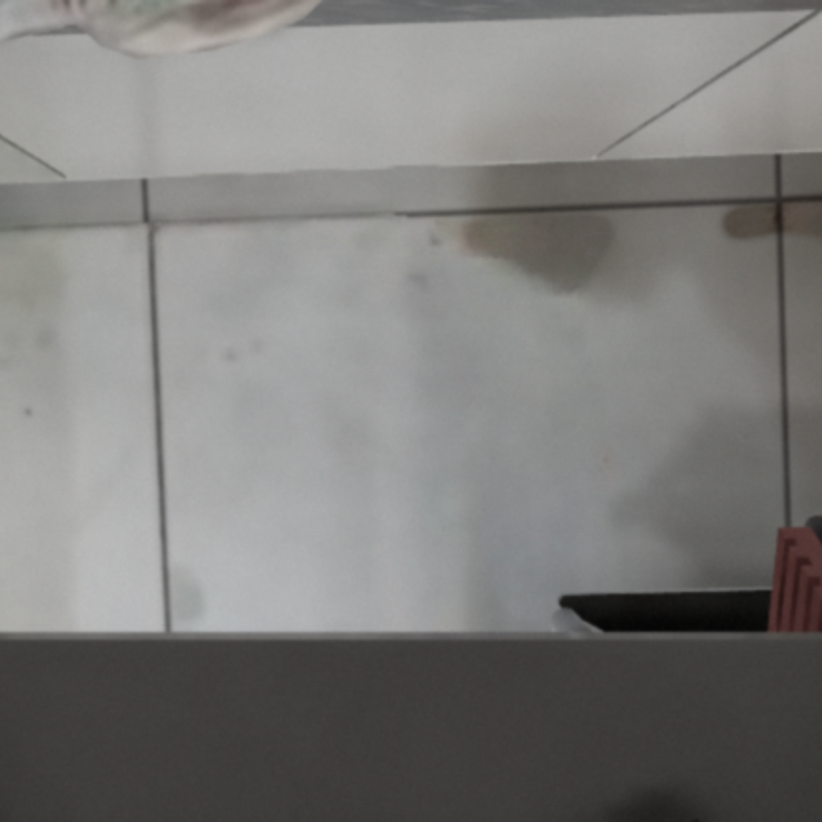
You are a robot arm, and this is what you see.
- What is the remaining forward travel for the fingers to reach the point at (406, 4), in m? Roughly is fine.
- 0.22m
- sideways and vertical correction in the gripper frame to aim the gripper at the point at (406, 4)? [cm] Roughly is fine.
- right 1cm / up 3cm
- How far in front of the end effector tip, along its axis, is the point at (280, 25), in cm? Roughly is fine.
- 15cm
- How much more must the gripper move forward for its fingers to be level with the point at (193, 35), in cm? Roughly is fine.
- 15cm
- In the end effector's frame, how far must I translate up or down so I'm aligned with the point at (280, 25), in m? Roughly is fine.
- up 0.04m
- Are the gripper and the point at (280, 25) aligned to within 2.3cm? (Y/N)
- N
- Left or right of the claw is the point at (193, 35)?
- left
